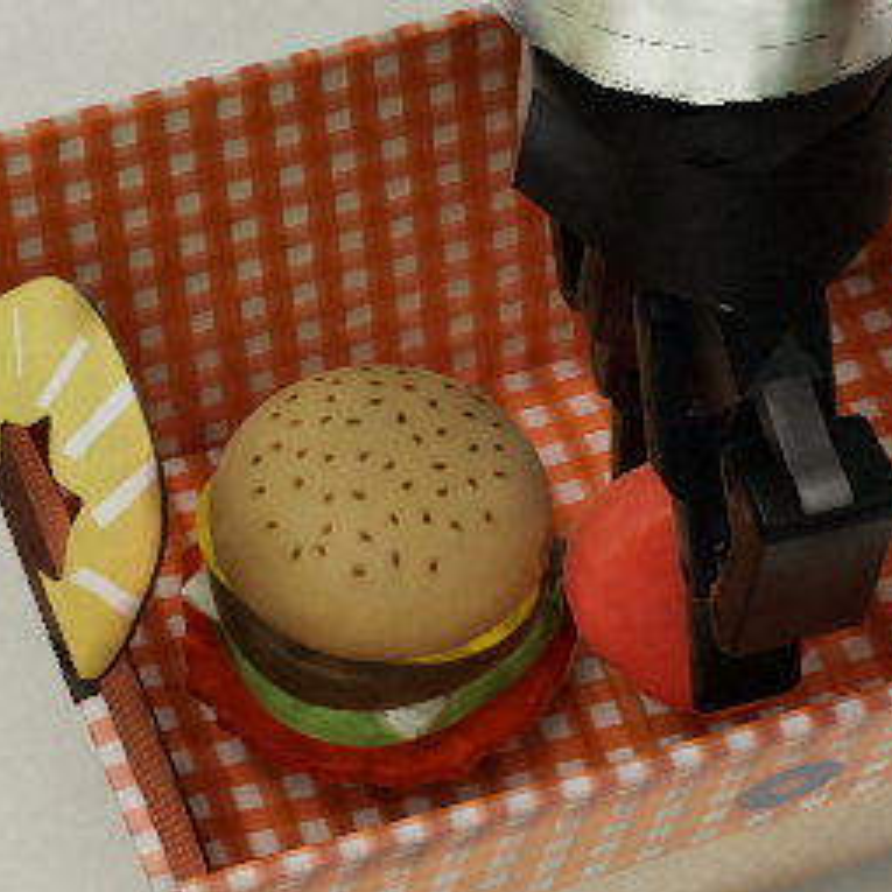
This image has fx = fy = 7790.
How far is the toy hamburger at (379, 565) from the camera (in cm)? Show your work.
Real size ≈ 8.1 cm
Endpoints: (379, 363), (379, 787)
Size in pixels = 787 − 363 = 424 px
Distance from the camera = focal length × real size / size in pixels = 7790 × 8.1 / 424 = 148.8 cm
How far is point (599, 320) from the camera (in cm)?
146.2
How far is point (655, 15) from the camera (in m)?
1.334
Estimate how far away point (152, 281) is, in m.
1.525
